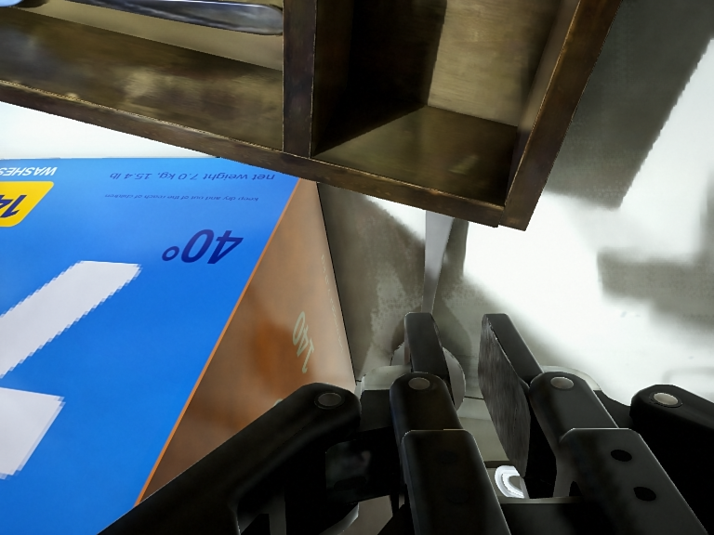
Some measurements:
Operator: What's the distance to the long handled spoon seen at (439, 235) from the camera position, in cm?
Robot: About 25.2 cm.
Operator: For the tool to point directly at the spot at (246, 123), does it move up or down in the camera picture?
Robot: Up.
Operator: How far forward is the spot at (688, 258), measured from the fingertips along where the gripper points, in cm?
Robot: About 7.2 cm.
Operator: how far in front of the tool tip is the spot at (246, 123), along the approach
(in cm)
Robot: About 4.4 cm.
Operator: What's the planar correction from the current tool axis to the spot at (299, 40), in cm?
Robot: 4.1 cm to the left, 8.0 cm up.
Operator: Tell me the sideways offset of the spot at (246, 123) relative to the end effector. (in cm)
Robot: 6.1 cm to the left.
